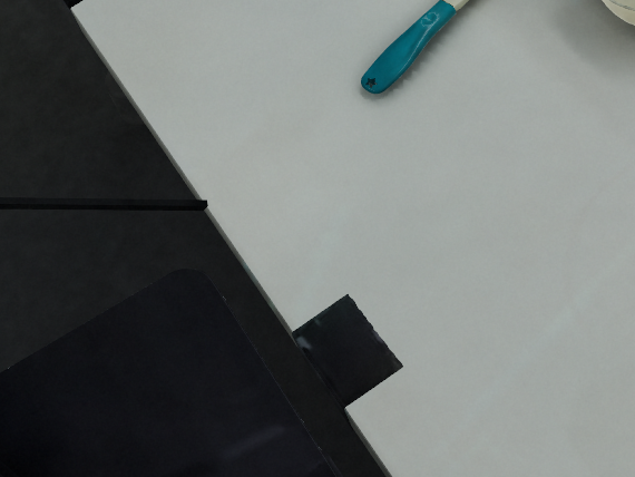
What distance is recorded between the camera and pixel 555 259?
0.657 metres

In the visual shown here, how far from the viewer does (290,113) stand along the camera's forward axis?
2.410 ft

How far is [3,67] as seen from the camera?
1.856m

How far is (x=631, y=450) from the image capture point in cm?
60.1

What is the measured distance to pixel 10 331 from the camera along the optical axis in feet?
5.354

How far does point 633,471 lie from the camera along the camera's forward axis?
0.596 m

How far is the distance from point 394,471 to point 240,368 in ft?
0.316

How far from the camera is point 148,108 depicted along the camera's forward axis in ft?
2.479

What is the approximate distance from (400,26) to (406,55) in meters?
0.031

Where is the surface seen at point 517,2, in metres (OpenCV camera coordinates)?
(0.112, -0.132, 0.743)

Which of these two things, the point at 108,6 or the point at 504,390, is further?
the point at 108,6

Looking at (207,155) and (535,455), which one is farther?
(207,155)

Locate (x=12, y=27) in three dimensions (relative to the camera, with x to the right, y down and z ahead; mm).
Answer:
(-436, -302, 1892)

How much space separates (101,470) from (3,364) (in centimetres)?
100.4

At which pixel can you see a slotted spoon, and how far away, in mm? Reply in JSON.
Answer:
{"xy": [430, 23], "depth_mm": 732}

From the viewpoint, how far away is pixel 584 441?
0.608m

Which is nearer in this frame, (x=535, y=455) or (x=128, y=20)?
(x=535, y=455)

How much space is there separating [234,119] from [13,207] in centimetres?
55.2
